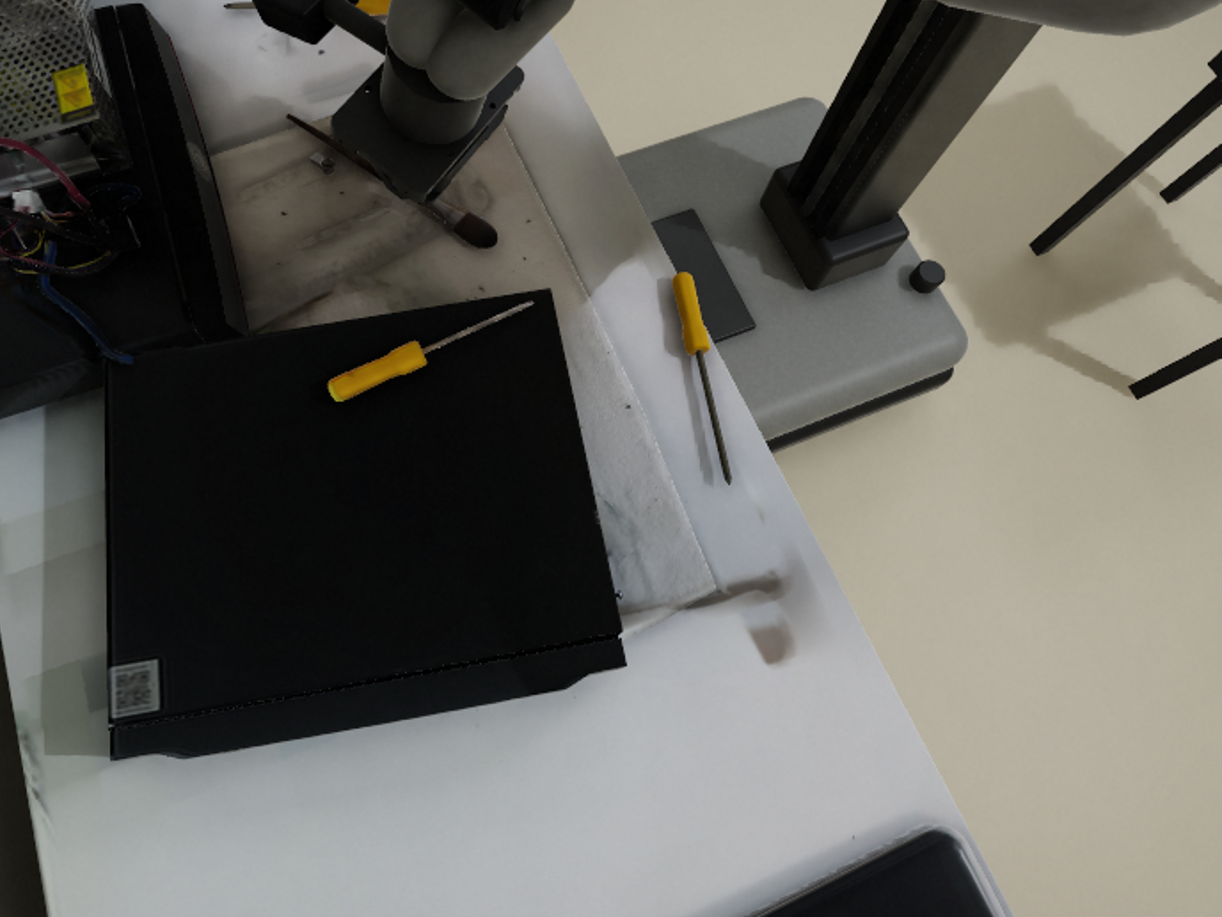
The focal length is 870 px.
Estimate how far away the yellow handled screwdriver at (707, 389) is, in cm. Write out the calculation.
Physical size ≈ 14.0 cm
Edge pixels: (679, 273), (731, 483)
Apparent size = sqrt((731 - 679)^2 + (483 - 273)^2) = 216 px
Distance from the camera = focal length * physical size / apparent size = 870 * 14.0 / 216 = 56.4 cm
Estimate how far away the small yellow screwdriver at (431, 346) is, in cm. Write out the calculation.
Physical size ≈ 12.4 cm
Edge pixels: (330, 392), (532, 302)
Apparent size = sqrt((532 - 330)^2 + (392 - 302)^2) = 221 px
Distance from the camera = focal length * physical size / apparent size = 870 * 12.4 / 221 = 48.8 cm
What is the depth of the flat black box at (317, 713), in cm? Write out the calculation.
Physical size ≈ 25.7 cm
Edge pixels: (110, 754), (624, 654)
Apparent size = sqrt((624 - 110)^2 + (754 - 654)^2) = 524 px
Distance from the camera = focal length * physical size / apparent size = 870 * 25.7 / 524 = 42.7 cm
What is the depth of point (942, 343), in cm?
117.9
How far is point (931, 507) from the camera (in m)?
1.291
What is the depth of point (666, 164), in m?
1.265
